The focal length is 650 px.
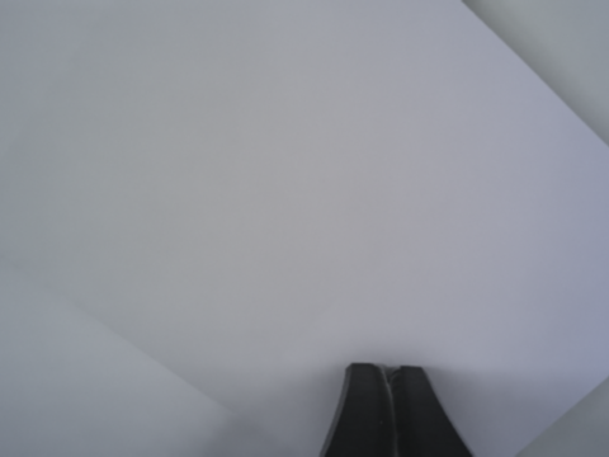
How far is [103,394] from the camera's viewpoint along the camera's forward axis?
111mm

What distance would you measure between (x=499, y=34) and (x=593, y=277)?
4.1cm

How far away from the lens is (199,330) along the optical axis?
0.11 meters

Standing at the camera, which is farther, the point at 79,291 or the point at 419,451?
the point at 79,291

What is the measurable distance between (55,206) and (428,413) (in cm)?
6.4

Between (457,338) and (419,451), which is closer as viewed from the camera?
(419,451)

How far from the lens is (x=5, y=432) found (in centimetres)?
11.2

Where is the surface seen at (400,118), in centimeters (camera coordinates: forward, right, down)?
(9.4, 1.4, -1.6)

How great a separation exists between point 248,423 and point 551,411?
0.05 metres

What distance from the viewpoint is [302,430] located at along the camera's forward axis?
11.6cm

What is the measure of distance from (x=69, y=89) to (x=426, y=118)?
0.05 meters

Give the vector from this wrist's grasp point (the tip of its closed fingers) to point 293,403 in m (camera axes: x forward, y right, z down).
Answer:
(0.001, -0.016, -0.001)

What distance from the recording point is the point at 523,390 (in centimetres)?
11.0

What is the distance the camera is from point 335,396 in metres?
0.11

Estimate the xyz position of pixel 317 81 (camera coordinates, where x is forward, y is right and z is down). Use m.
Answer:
(0.093, 0.002, -0.021)

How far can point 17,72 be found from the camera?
0.310ft

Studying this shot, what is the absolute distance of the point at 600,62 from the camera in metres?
0.09

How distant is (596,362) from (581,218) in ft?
0.09

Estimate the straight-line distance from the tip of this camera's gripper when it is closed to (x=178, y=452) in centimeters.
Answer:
3.7

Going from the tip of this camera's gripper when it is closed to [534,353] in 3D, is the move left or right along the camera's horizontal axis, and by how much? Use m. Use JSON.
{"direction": "right", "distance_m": 0.024}

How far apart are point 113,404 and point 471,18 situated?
3.28 inches

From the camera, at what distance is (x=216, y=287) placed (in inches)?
4.17

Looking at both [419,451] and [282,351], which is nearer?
[419,451]

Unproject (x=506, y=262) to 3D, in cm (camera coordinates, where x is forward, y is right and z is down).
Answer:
(10.1, 3.2, 0.5)
